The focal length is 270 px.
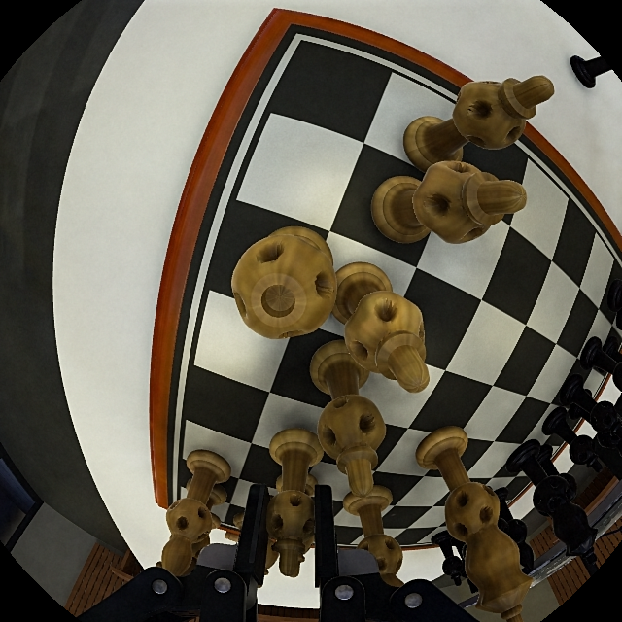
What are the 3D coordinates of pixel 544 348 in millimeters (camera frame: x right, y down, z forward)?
(144, 23, 119)

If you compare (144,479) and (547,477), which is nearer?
(547,477)

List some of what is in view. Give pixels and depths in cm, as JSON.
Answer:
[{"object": "tan pawn", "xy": [293, 507], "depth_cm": 7.8}]

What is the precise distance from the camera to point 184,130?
0.321 ft

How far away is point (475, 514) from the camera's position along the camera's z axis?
0.08 m

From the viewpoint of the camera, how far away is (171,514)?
0.09 meters

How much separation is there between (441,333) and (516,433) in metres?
0.12

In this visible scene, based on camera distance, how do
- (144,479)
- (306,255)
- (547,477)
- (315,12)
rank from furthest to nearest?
1. (144,479)
2. (547,477)
3. (315,12)
4. (306,255)

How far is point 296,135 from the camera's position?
90 millimetres

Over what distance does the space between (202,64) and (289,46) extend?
48 millimetres

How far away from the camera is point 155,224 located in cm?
11.2

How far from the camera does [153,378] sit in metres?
0.13

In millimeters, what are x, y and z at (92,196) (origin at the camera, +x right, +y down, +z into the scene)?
(-123, -65, 105)

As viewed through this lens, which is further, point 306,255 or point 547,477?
point 547,477

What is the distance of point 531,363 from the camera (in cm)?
12.2

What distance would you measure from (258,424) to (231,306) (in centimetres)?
6.5

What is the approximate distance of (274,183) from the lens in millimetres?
96

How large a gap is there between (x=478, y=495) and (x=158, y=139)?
23.1cm
